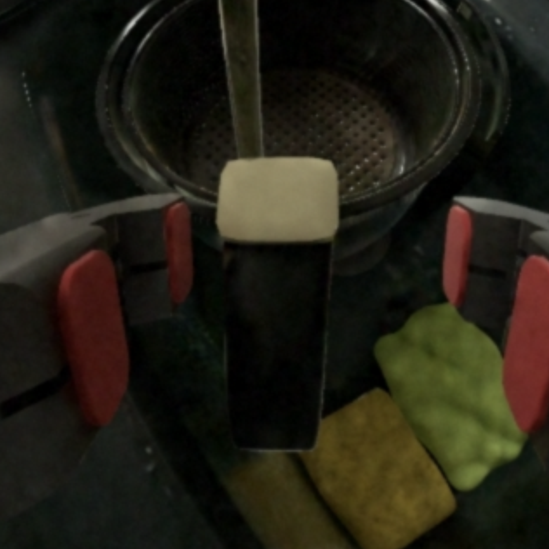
more distant of the point at (117, 471) / the black fryer pot @ (487, 98) - the black fryer pot @ (487, 98)
camera distance the point at (191, 391) minus the point at (541, 409) - 13.5 cm
the yellow sponge @ (369, 450) z-depth - 23.6 cm
